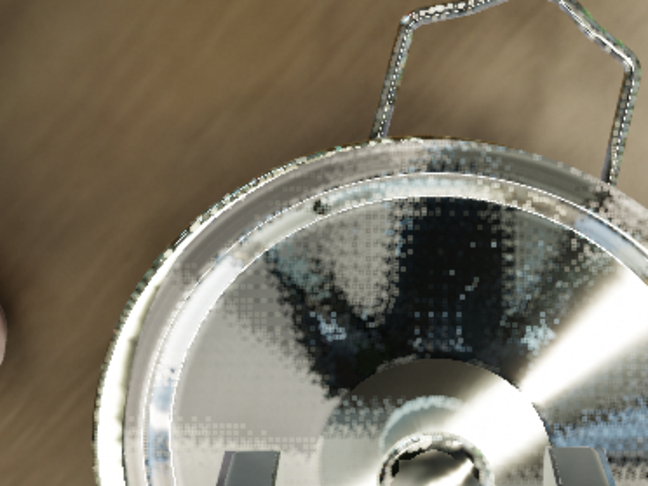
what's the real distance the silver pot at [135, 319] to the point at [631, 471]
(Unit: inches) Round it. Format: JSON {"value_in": 3}
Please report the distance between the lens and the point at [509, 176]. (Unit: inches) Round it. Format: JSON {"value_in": 7}
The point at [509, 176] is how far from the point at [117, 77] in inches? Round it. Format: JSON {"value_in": 3}
